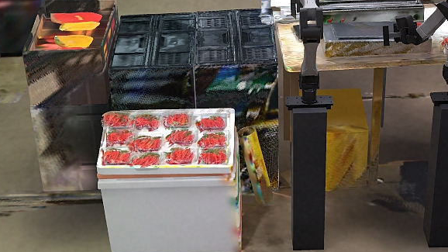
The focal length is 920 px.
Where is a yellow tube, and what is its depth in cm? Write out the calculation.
Position in the image: (249, 137)
Edges: (245, 127), (266, 203)
Span in pixels = sqrt((266 - 245)**2 + (203 - 127)**2) = 79 px
True span ~ 40.1 cm
Distance = focal length * true span / span in pixels = 920 * 40.1 / 79 = 467.0 cm
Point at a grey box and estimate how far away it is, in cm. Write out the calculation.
Position in the image: (156, 223)
Edges: (102, 199), (240, 192)
Span in pixels = sqrt((240 - 102)**2 + (199 - 192)**2) = 138 px
True span ~ 60.8 cm
Distance = focal length * true span / span in pixels = 920 * 60.8 / 138 = 405.3 cm
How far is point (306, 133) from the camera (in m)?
3.883
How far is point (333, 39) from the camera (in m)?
4.182
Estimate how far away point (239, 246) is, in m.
4.171
